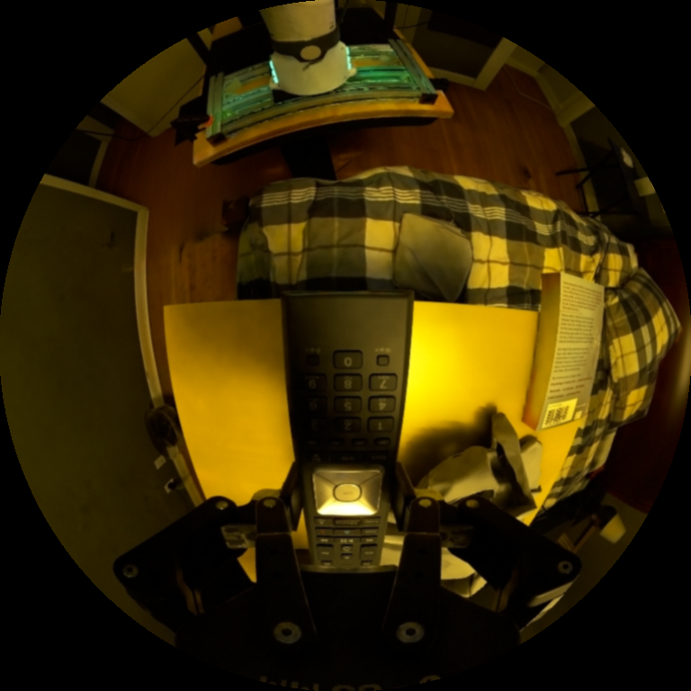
- Compared with the black remote control seen at (330, 366), is the plaid pillow seen at (614, 313) closer to the camera? (Y/N)
= N
- How much distance lies between the surface at (345, 492) and the folded grey cloth seen at (417, 262), point to point, in mm? Digits only.
= 569
- which of the paperback book seen at (557, 372) and the folded grey cloth seen at (417, 262) does the camera see from farther away
= folded grey cloth
- what is distance between the plaid pillow seen at (614, 313) and the black remote control seen at (330, 366)
In mm, please. Digits only.
= 1155
